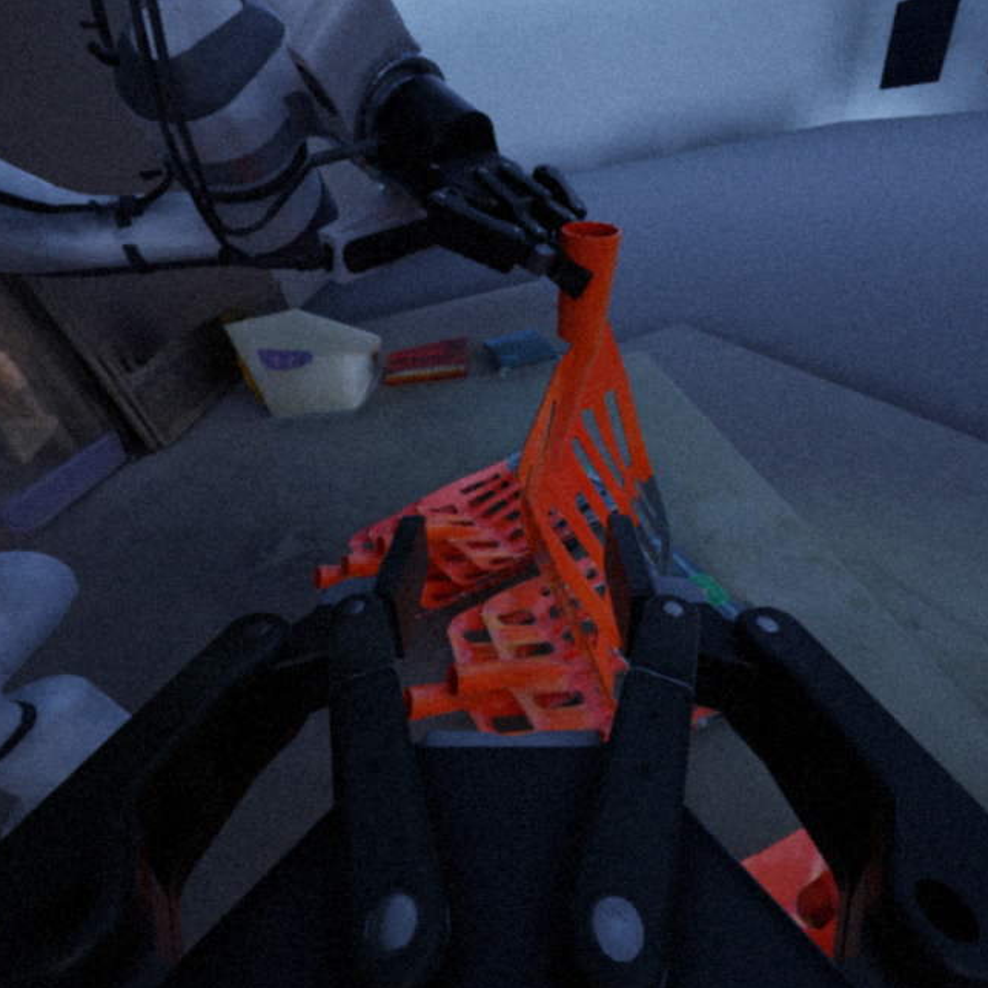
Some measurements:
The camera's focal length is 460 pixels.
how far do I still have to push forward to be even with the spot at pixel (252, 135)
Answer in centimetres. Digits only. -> 23.3
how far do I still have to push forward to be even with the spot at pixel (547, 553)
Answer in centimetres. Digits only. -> 10.0
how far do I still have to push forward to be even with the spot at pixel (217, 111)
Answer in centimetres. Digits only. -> 21.4
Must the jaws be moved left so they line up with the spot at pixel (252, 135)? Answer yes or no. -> yes
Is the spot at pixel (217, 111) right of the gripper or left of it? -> left
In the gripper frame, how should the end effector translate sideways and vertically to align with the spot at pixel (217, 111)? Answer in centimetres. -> 18.8 to the left / 16.6 up
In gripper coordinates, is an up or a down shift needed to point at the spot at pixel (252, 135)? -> up
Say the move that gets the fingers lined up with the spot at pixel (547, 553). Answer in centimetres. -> 1.6 to the right / 8.2 down
